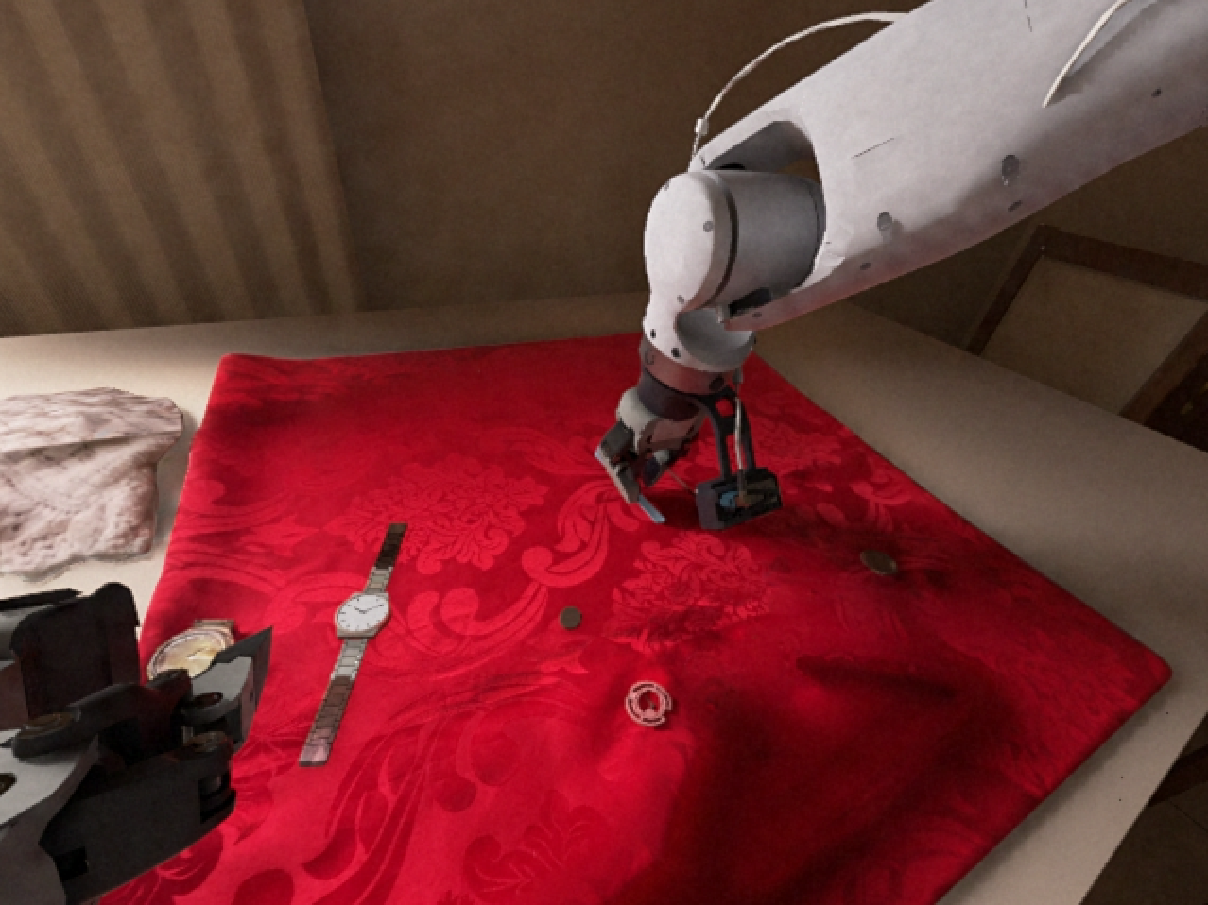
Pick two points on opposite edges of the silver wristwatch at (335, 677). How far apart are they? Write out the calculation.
Real span ≈ 19.6 cm
Endpoints: (298, 761), (405, 523)
Span in pixels = √((405 - 298)² + (761 - 523)²) = 261 px
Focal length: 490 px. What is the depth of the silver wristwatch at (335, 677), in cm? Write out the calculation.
Distance from the camera = focal length × real span / span in pixels = 490 × 19.6 / 261 = 36.8 cm
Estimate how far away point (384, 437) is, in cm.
54.2
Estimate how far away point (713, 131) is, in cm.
115.3
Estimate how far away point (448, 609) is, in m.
0.379
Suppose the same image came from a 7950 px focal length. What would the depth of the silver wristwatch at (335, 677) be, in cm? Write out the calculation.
Distance from the camera = focal length × real span / span in pixels = 7950 × 19.6 / 261 = 597.0 cm
